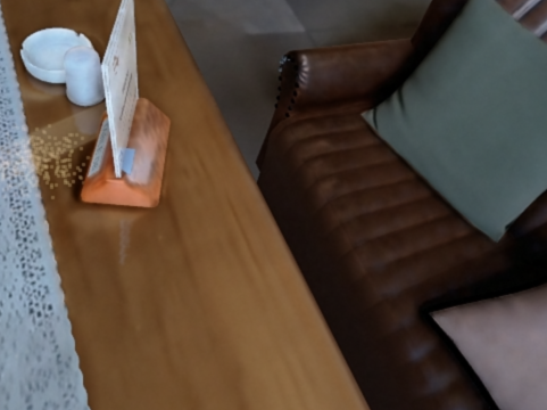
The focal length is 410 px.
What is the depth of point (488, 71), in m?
0.888
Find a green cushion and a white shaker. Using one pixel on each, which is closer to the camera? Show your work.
Green cushion: pixel (488, 99), depth: about 88.7 cm
White shaker: pixel (83, 92), depth: about 52.7 cm
Depths: 52.7 < 88.7
Answer: white shaker
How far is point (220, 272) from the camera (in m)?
0.446
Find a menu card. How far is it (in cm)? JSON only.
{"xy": [124, 173], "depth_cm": 44.3}
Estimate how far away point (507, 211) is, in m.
0.907
